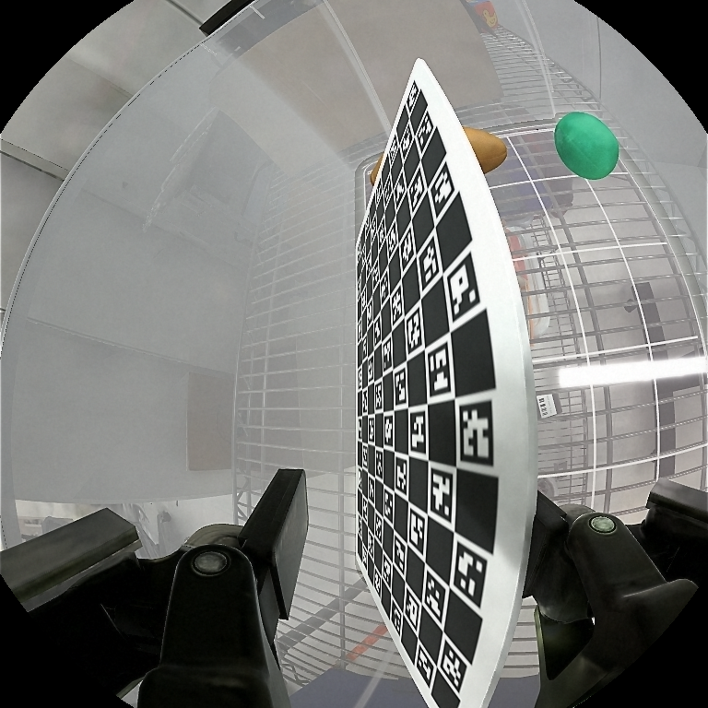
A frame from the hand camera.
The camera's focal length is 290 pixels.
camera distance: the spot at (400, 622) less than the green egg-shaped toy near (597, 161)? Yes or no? Yes
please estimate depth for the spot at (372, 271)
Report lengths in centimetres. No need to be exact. 20
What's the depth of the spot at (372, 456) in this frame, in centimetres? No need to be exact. 17
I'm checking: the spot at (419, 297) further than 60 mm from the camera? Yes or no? Yes
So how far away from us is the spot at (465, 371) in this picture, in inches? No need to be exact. 3
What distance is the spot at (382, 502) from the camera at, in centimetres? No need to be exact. 14
